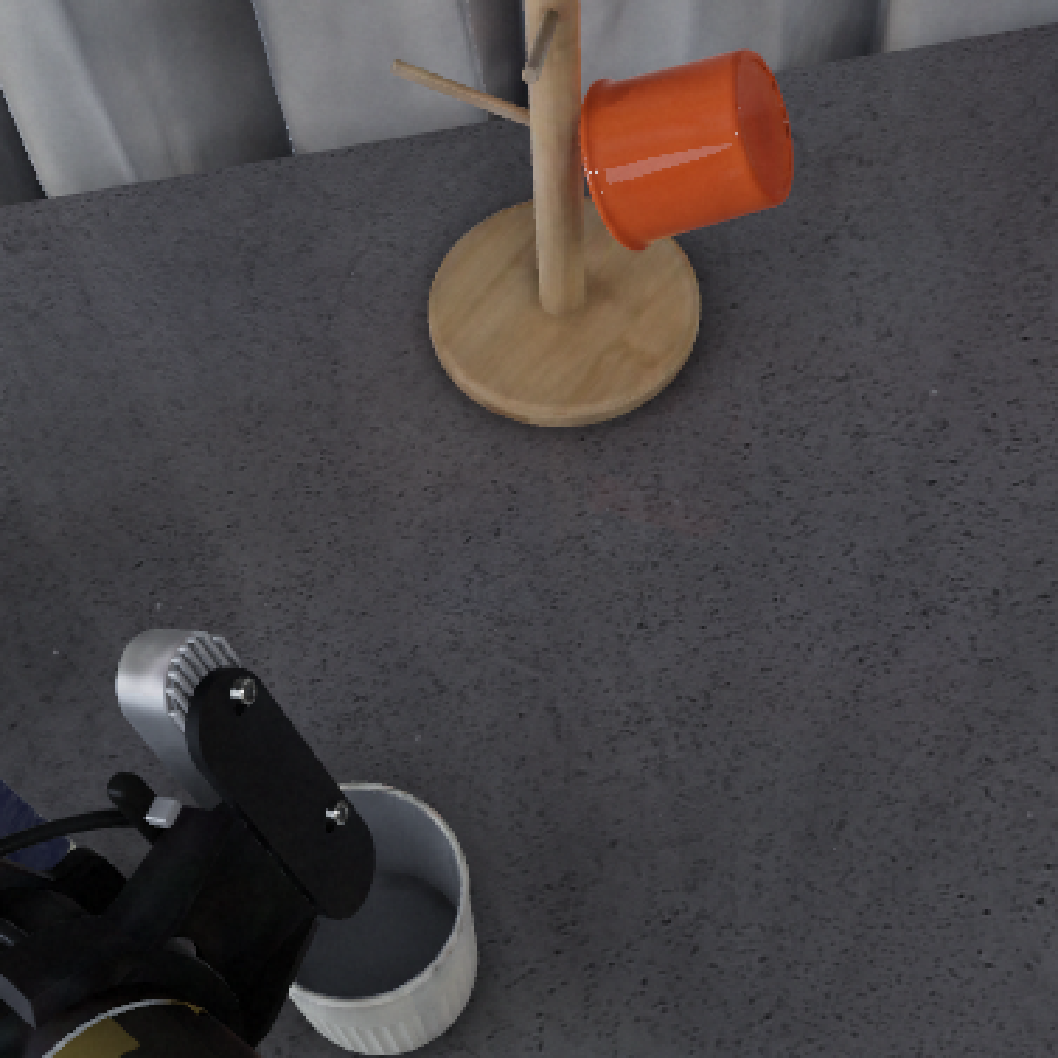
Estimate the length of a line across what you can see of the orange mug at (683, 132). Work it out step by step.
Actual size ≈ 6.6 cm
Edges: (669, 67), (704, 227)
Size in the image = √((704 − 669)² + (227 − 67)²) = 164 px
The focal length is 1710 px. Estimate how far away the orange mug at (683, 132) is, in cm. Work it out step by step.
Distance = focal length × actual size / size in the image = 1710 × 6.6 / 164 = 68.8 cm
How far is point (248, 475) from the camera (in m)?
0.811
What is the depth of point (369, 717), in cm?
74.4
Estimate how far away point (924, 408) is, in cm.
78.9
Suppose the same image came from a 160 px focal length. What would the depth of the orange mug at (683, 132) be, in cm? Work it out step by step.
Distance = focal length × actual size / size in the image = 160 × 6.6 / 164 = 6.4 cm
